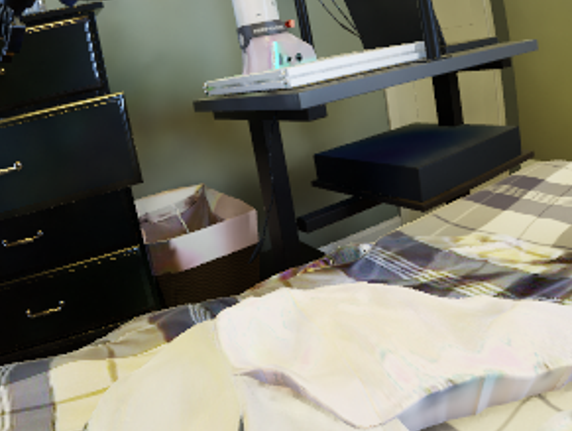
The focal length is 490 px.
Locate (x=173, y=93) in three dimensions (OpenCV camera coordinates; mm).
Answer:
(-410, -446, 1736)

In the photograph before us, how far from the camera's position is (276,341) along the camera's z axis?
1.562 ft

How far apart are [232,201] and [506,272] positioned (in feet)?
3.476

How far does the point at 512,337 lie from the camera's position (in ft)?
1.459

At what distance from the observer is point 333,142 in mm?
2131

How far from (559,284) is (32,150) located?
933 mm

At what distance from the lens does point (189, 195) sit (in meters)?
1.817

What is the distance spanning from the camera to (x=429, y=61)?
3.596ft

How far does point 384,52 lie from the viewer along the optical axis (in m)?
1.087

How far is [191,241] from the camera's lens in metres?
1.386

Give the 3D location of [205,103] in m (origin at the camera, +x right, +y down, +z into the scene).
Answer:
(-0.228, -0.318, 1.363)

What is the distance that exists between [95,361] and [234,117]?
87.9 centimetres

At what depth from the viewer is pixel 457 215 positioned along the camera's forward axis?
88.2 cm

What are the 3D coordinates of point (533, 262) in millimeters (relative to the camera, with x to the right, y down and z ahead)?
(361, 77, 659)

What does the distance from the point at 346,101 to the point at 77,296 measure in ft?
4.645

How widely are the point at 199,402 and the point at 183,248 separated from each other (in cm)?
101.6

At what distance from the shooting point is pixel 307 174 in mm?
2097
